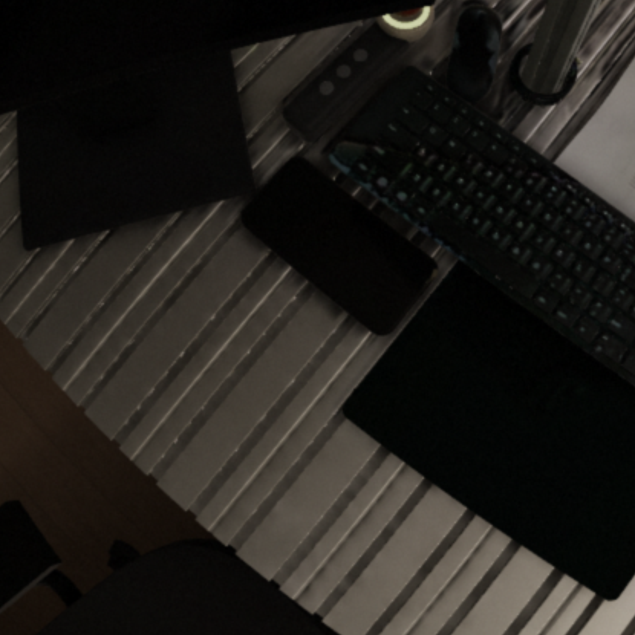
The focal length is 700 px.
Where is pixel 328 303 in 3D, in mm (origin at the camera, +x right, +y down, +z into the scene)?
(8, -11, 535)

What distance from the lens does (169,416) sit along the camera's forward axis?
537mm

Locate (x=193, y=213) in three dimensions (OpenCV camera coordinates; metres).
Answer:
(-0.102, -0.081, 0.559)

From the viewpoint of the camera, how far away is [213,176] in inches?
21.68

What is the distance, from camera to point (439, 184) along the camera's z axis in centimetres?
52.5

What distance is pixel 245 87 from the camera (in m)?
0.584

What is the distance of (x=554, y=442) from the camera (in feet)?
1.634

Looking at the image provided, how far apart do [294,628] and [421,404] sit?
39.6 cm

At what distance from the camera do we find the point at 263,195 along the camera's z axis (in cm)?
54.5

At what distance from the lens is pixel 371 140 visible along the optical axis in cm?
53.9

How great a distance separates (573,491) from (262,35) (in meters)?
0.398

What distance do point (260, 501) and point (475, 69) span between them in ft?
1.243

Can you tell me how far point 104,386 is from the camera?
1.818 feet

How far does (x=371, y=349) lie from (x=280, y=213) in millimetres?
126

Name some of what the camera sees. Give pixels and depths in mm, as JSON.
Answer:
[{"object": "computer mouse", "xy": [479, 77], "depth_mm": 526}, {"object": "dark elongated box", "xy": [343, 84], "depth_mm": 532}, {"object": "black phone", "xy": [322, 228], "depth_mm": 535}]
